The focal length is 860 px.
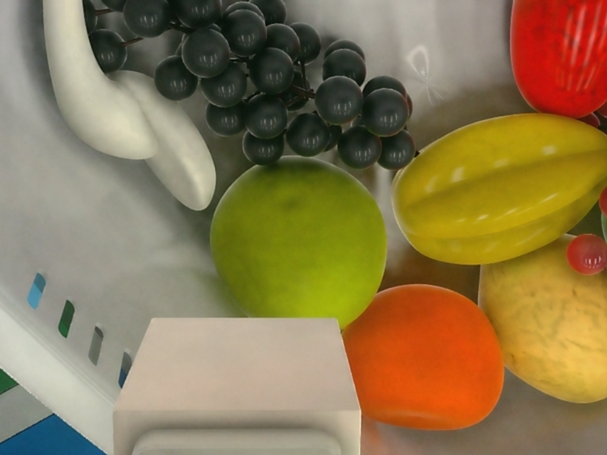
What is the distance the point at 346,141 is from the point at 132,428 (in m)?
0.21

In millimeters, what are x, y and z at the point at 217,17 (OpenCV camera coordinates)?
(-30, -73, 298)

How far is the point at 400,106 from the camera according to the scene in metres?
0.29

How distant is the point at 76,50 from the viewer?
0.30 meters

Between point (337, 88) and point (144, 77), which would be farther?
point (144, 77)

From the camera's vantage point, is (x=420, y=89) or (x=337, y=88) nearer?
(x=337, y=88)

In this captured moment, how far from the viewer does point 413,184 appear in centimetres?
34.7

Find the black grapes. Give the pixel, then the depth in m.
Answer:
(295, 45), 0.312 m

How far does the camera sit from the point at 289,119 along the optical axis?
0.36 metres

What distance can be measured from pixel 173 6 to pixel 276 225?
0.09 m

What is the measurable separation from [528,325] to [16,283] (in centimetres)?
21.9

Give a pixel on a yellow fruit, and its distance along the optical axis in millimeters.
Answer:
(519, 165), 341 millimeters

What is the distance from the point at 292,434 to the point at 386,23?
0.27 metres

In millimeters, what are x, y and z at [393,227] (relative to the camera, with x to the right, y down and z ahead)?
(41, 0, 391)

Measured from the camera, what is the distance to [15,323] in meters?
0.21

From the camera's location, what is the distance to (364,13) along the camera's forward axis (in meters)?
0.35

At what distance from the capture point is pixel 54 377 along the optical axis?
0.724 ft

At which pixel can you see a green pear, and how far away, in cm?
(266, 247), 31.1 cm

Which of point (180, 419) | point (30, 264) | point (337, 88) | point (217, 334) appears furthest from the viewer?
point (337, 88)

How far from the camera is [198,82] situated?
31.1 cm
